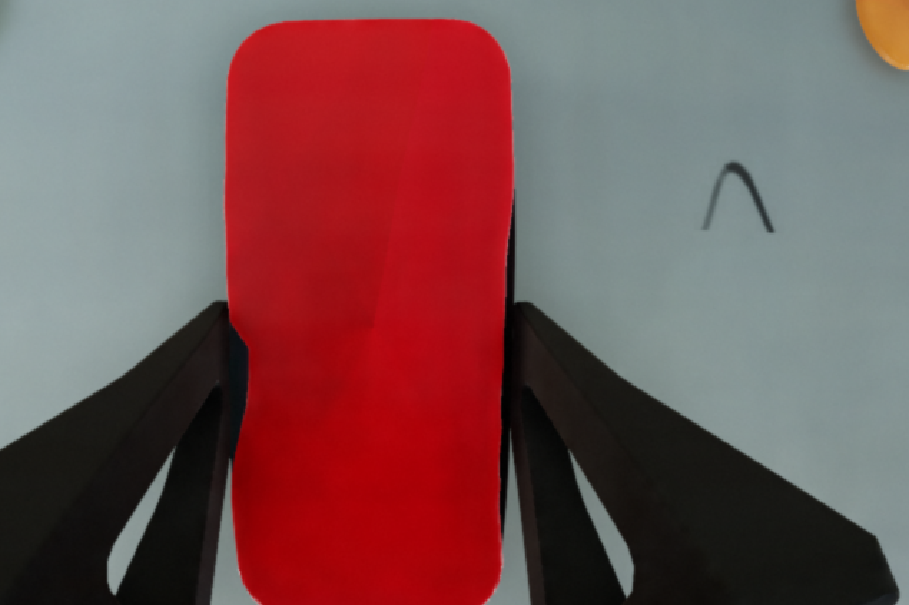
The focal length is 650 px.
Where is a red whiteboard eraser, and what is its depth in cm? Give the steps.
Pixel: (358, 507)
Edges: (229, 319), (513, 319)
Size in pixels = 513 - 229 = 284 px
Actual size: about 4.8 cm
Distance from the camera = focal length * actual size / size in pixels = 650 * 4.8 / 284 = 11.0 cm
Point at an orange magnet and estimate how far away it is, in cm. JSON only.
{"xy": [905, 39], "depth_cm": 11.5}
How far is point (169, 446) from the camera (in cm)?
7.9
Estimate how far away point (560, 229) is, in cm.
12.7
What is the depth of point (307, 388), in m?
0.11
